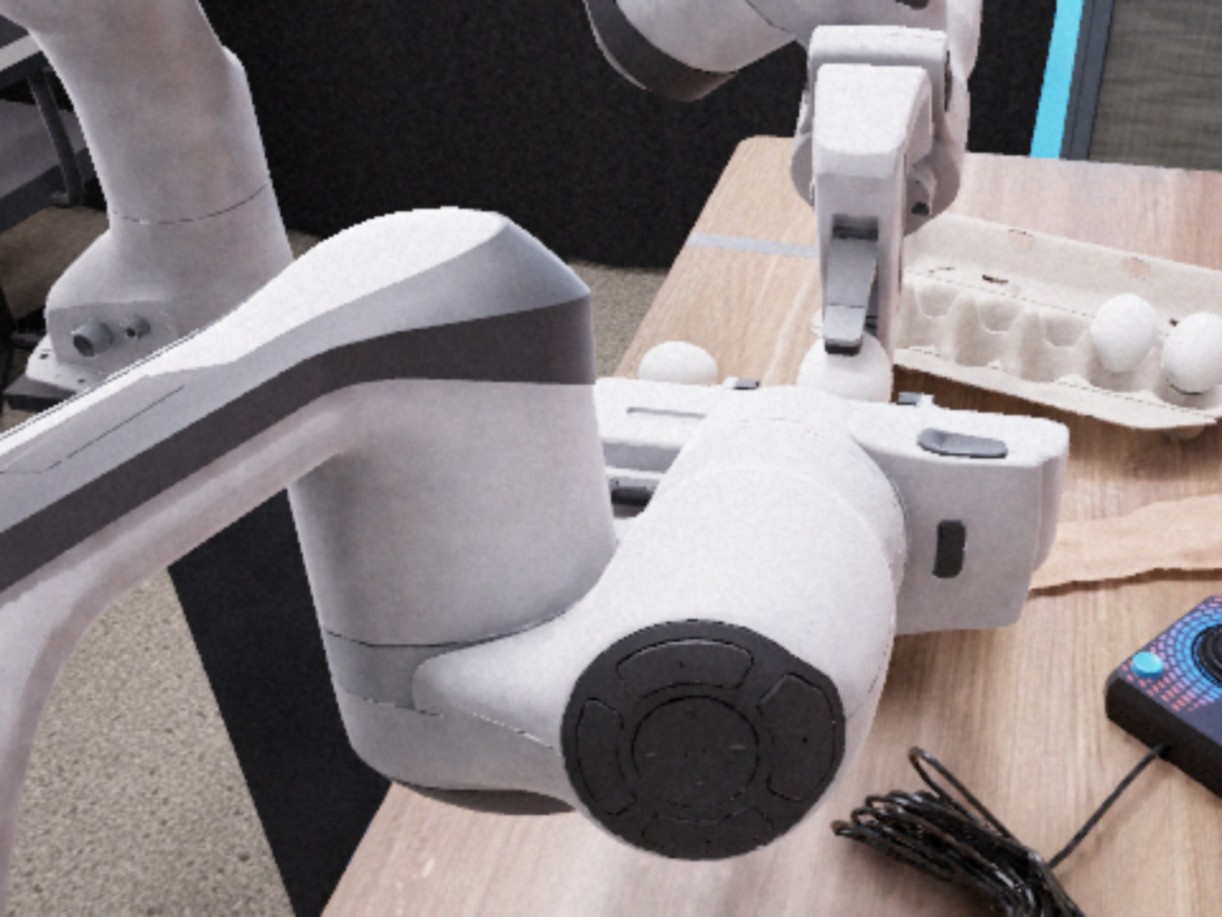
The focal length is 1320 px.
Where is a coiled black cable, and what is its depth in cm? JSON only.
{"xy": [1004, 859], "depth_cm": 61.6}
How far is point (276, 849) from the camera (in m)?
1.305
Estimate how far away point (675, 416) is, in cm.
52.8
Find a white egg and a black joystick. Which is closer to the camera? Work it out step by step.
White egg: pixel (1118, 350), depth ≈ 89.3 cm
Black joystick: pixel (1215, 717), depth ≈ 65.8 cm
Compare the depths: 65.8 < 89.3
Answer: black joystick
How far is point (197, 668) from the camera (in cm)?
194.1
